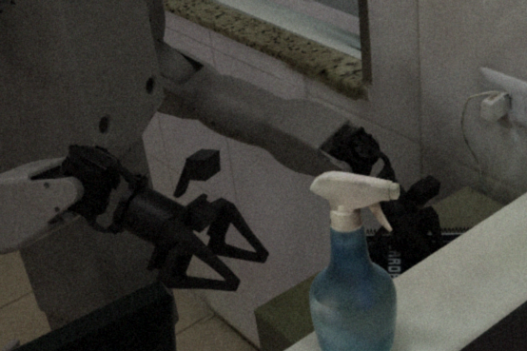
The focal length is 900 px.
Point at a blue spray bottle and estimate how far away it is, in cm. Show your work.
Location: (369, 301)
Edge pixels: (309, 298), (396, 290)
Apparent size = √((396 - 309)² + (298 - 290)²) = 87 px
Actual size ≈ 9.6 cm
Depth = focal length · actual size / apparent size = 900 · 9.6 / 87 = 99.3 cm
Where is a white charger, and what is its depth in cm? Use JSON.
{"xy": [494, 107], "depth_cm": 141.6}
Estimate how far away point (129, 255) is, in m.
1.47
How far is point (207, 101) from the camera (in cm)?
156.1
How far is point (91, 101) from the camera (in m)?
1.21
